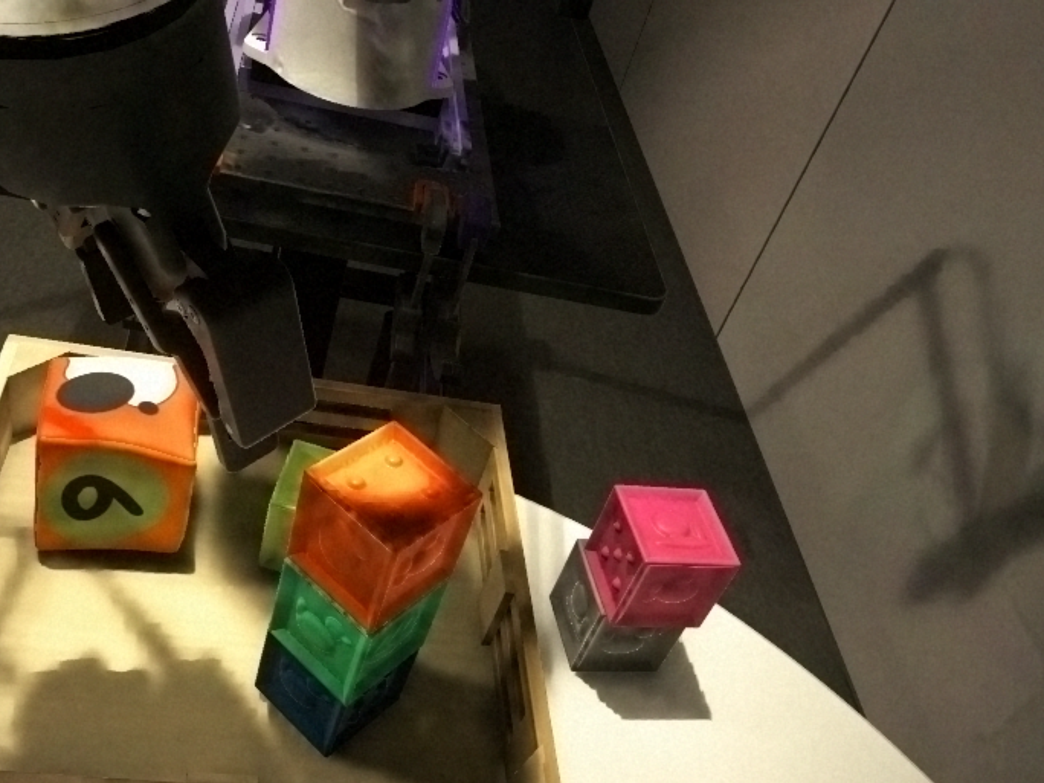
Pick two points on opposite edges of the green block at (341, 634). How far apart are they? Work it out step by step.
Real span: about 7.4 cm
Endpoints: (268, 626), (422, 644)
Span in pixels = sqrt((422 - 268)^2 + (644 - 626)^2) = 155 px
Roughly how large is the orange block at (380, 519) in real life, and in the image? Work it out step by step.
Real span: about 7.5 cm
Endpoints: (318, 586), (439, 456)
Span in pixels = sqrt((439 - 318)^2 + (586 - 456)^2) = 178 px
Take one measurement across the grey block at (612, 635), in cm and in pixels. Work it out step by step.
Real span: about 7.3 cm
Endpoints: (555, 583), (652, 671)
Span in pixels = sqrt((652 - 555)^2 + (671 - 583)^2) = 131 px
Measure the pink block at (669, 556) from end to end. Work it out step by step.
Real span: about 8.4 cm
Endpoints: (586, 555), (738, 558)
Span in pixels = sqrt((738 - 586)^2 + (558 - 555)^2) = 152 px
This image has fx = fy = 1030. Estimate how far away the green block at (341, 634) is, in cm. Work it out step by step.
Depth = focal length * real span / span in pixels = 1030 * 7.4 / 155 = 49.2 cm
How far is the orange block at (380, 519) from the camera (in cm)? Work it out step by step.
Depth = focal length * real span / span in pixels = 1030 * 7.5 / 178 = 43.4 cm
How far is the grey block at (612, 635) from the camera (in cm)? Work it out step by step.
Depth = focal length * real span / span in pixels = 1030 * 7.3 / 131 = 57.4 cm
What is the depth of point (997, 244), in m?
1.43
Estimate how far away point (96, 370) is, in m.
0.55
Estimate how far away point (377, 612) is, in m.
0.42
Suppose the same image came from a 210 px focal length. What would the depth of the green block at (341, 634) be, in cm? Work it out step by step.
Depth = focal length * real span / span in pixels = 210 * 7.4 / 155 = 10.0 cm
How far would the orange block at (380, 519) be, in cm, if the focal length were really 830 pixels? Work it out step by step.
Depth = focal length * real span / span in pixels = 830 * 7.5 / 178 = 35.0 cm
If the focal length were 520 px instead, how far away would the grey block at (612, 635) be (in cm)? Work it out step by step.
Depth = focal length * real span / span in pixels = 520 * 7.3 / 131 = 29.0 cm
